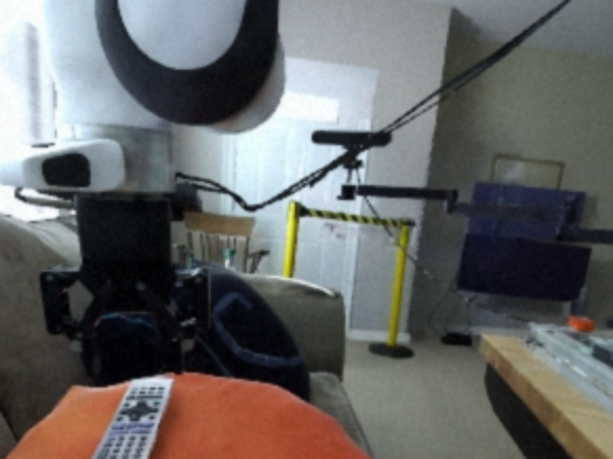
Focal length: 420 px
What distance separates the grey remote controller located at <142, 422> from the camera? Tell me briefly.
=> The depth is 39.8 cm.
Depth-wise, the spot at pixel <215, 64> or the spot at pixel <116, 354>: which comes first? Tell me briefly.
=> Should be the spot at pixel <215, 64>.
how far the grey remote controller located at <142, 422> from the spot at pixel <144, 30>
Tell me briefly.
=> Approximately 34.7 cm.
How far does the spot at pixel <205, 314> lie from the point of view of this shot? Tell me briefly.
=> Looks like 38.5 cm.
